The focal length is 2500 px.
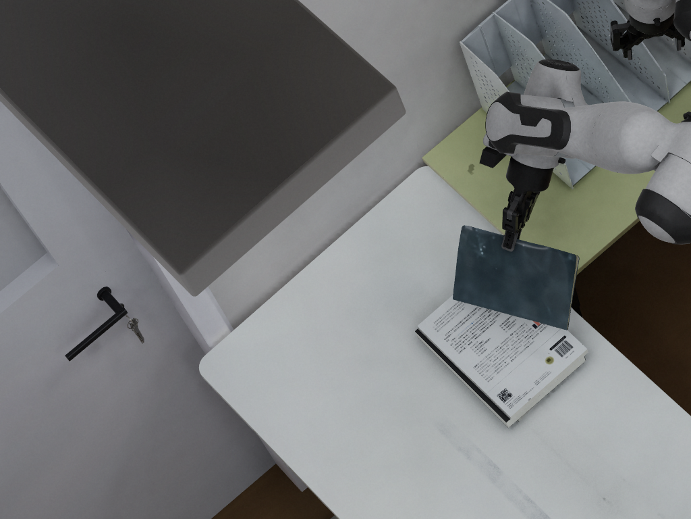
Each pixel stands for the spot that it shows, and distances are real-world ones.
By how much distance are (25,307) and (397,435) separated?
694 millimetres

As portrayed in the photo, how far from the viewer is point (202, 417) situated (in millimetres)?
4951

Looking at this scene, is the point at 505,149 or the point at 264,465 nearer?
the point at 505,149

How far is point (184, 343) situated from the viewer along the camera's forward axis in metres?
4.73

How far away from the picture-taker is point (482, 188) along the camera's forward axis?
461.9 cm

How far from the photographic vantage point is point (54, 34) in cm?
243.1

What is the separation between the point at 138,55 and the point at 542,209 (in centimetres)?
224.7

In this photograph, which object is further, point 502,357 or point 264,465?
point 264,465

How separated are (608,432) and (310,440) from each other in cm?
53.7

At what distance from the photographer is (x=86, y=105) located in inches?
93.78

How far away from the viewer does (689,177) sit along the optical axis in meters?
3.70

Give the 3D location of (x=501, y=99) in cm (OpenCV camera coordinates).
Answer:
(25.3, -26.0, 405.1)

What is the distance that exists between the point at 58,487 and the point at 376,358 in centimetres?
70.4

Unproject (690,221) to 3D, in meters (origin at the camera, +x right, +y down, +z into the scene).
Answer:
(0.511, -0.055, 3.703)

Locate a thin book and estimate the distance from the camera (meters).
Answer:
(482, 278), 4.333 meters

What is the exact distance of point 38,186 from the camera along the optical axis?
13.583 feet

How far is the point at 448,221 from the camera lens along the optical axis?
461.9cm

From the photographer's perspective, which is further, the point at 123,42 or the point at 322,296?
the point at 322,296
